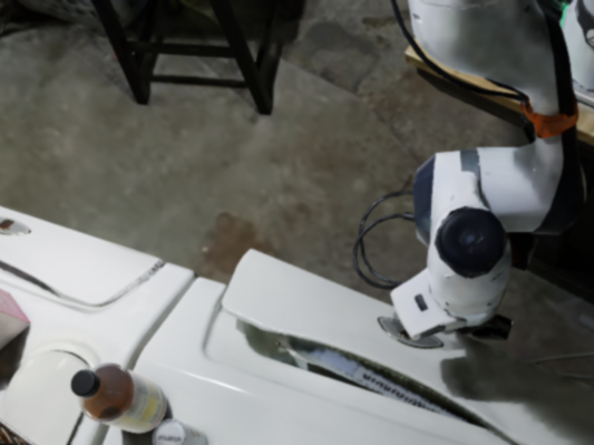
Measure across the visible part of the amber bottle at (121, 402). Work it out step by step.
True span ≈ 6.8 cm
Edge pixels: (111, 425), (135, 372)
Apparent span = √((135 − 111)² + (425 − 372)²) = 58 px
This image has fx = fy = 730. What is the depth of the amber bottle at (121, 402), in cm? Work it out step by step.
Distance from the camera = focal length × true span / apparent span = 730 × 6.8 / 58 = 85.6 cm
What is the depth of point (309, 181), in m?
2.096
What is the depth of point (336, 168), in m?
2.093
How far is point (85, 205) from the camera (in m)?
2.231
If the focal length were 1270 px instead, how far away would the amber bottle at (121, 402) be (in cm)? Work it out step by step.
Distance from the camera = focal length × true span / apparent span = 1270 × 6.8 / 58 = 148.9 cm
